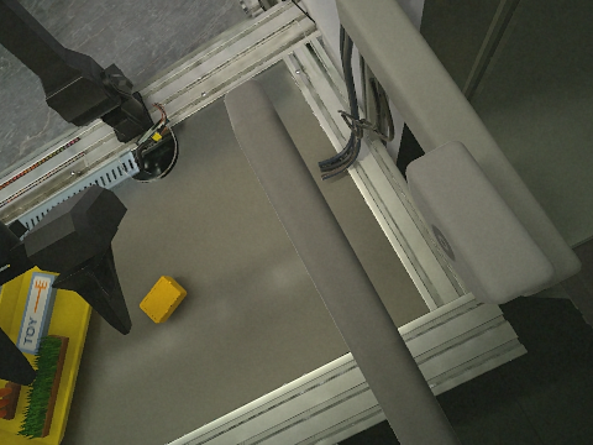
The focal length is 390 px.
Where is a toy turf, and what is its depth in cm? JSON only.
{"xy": [37, 406], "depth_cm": 55.8}
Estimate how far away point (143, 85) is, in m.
0.66
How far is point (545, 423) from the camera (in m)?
1.08
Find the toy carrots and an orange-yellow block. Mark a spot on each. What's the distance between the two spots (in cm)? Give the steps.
Toy carrots: pixel (5, 409), depth: about 58.4 cm
Orange-yellow block: pixel (151, 304), depth: about 55.2 cm
Gap across the image: about 28.1 cm
Depth gap = 58.4 - 55.2 = 3.2 cm
Total distance = sqrt(gap across the image^2 + depth gap^2) = sqrt(28.1^2 + 3.2^2) = 28.3 cm
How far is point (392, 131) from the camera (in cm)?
28.0
